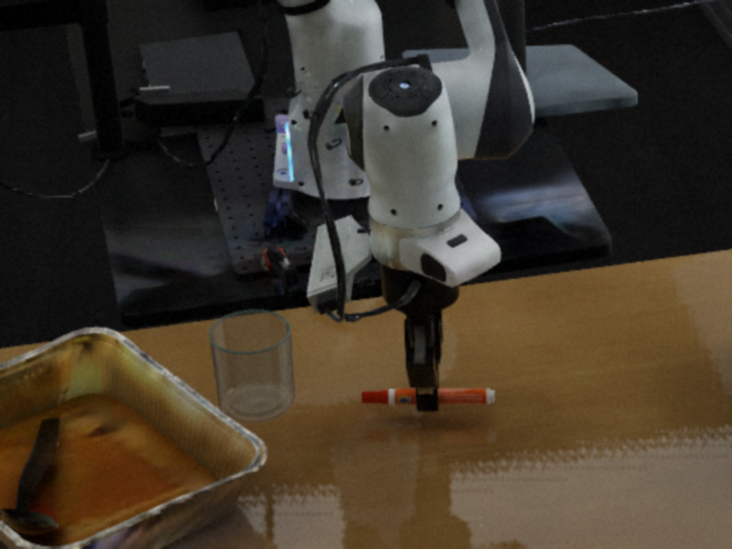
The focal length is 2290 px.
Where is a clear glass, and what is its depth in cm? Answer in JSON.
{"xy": [250, 379], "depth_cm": 228.0}
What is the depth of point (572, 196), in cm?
282.8
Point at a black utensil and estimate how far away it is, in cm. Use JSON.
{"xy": [17, 521], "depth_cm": 212.1}
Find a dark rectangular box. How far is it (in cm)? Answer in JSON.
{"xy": [177, 107], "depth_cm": 303.8}
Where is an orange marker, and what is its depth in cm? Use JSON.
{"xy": [482, 399], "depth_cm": 228.1}
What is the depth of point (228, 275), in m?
2.721
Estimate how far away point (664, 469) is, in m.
2.203
